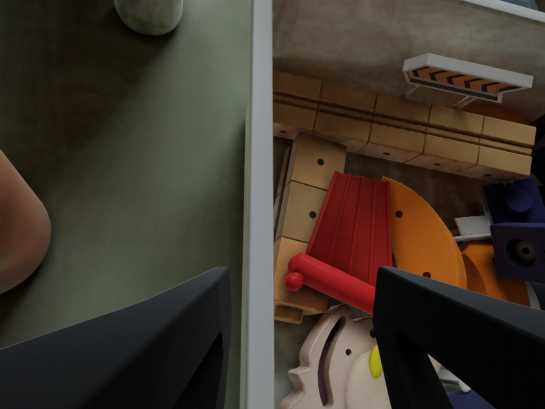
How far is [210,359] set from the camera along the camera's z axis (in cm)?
7.0

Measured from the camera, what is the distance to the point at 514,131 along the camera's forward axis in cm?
24.9

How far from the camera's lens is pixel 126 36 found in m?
0.272

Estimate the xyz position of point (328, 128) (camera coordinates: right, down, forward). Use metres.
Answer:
(0.035, -0.048, 0.243)

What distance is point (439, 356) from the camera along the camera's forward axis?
0.054 meters

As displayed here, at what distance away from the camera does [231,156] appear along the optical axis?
26.6 cm

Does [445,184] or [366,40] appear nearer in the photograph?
[366,40]

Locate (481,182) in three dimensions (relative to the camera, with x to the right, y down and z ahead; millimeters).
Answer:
(172, -18, 319)

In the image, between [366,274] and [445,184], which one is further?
[445,184]

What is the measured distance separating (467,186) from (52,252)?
299 mm

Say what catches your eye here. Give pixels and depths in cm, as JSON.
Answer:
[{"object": "long tan track", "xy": [454, 130], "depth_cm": 24.9}]

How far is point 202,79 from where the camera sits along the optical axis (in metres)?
0.279

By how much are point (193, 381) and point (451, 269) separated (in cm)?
18.4

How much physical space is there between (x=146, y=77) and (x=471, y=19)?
0.209 m

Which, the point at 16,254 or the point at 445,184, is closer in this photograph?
the point at 16,254

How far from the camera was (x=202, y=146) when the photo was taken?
10.33 inches

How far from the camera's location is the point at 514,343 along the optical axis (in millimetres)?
38

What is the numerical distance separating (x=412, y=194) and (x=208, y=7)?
210mm
